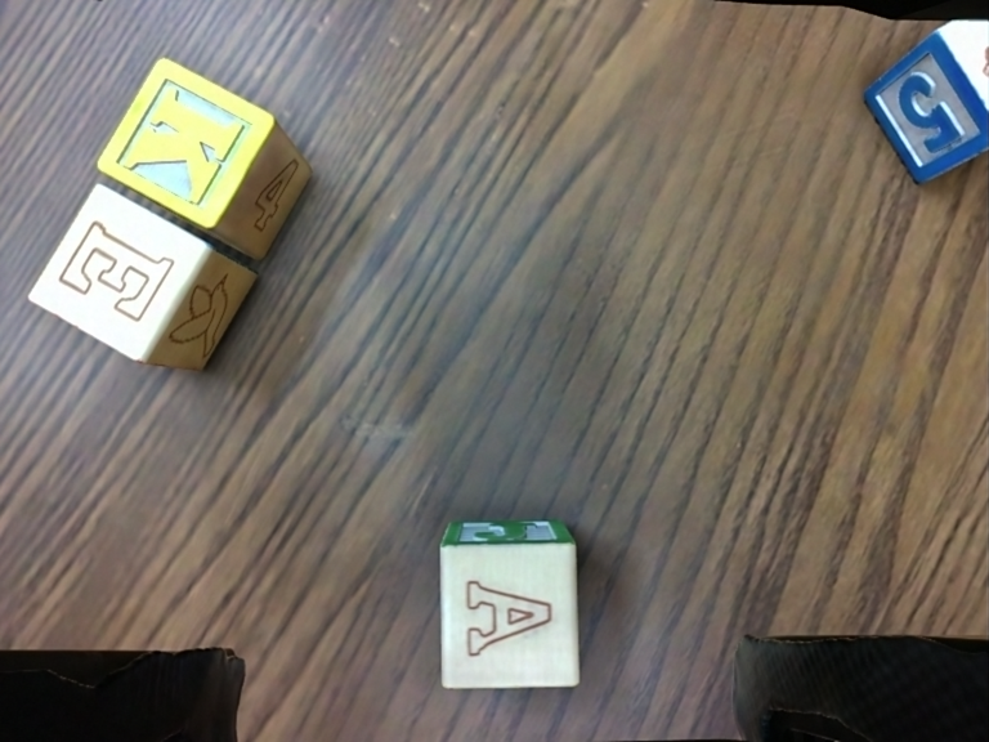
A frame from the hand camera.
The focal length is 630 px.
(1) Estimate the straight-line distance from the gripper tips to the wooden alphabet block near (x=510, y=570).
Solution: 44 mm, roughly.
(2) How far does the yellow topped cube near (x=227, y=186) sit to either side of the jaws?
Solution: Approximately 58 mm to the left.
(3) Can you confirm the point at (x=697, y=110) lies to the right of the end effector? Yes or no?
Solution: yes
(4) Would a move to the left bring the gripper in line with the point at (x=939, y=79)? Yes or no?
Solution: no
